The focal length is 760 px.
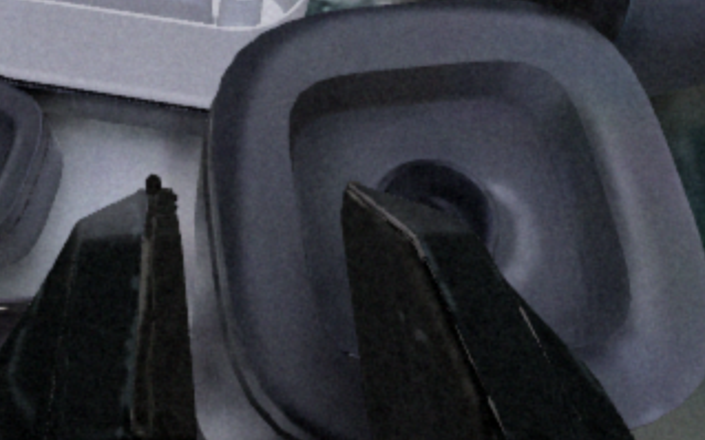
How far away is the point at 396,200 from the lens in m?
0.097

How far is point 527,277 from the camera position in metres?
0.141

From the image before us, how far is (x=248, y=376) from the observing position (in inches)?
4.75

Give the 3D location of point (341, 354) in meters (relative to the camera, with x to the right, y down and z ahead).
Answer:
(-0.003, 0.020, 0.118)

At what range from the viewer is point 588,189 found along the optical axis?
0.139 m

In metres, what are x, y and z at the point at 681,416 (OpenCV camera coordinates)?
(0.101, 0.062, 0.279)

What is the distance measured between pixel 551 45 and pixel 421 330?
8.7 cm

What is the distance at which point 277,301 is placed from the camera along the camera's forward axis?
0.118m

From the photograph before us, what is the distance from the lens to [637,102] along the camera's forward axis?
14.2 centimetres

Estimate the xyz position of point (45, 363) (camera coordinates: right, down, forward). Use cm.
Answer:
(-2.8, 1.3, 6.5)

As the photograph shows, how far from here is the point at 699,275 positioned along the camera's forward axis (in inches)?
5.29

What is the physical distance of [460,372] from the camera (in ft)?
0.216

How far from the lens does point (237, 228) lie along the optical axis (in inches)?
4.74

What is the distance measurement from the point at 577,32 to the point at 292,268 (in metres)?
0.068
